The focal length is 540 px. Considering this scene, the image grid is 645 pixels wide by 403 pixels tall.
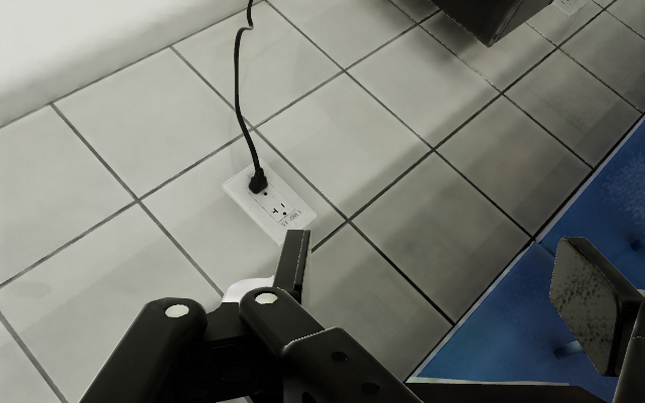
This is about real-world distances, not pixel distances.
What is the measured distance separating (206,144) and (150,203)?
0.396ft

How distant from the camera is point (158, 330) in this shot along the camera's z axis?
105mm

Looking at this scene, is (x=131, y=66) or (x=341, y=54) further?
(x=341, y=54)

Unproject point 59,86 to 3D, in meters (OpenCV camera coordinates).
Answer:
(-0.366, -0.161, 0.748)

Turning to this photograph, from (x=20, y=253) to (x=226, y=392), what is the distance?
2.060 ft

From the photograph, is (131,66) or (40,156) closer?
(40,156)

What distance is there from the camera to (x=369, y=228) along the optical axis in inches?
29.77

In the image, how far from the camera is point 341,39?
0.933 m

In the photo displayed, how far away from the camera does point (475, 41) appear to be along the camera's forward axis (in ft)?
3.284

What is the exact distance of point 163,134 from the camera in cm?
76.5

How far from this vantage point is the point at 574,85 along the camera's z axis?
0.997 metres

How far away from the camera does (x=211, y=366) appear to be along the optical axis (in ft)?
0.366

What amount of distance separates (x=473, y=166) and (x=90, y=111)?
22.82 inches

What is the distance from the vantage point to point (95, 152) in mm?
730

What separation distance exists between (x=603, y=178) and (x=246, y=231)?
17.82 inches

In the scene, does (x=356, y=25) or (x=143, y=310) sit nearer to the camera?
(x=143, y=310)

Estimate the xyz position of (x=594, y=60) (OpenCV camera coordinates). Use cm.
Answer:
(52.9, -27.4, 104.4)
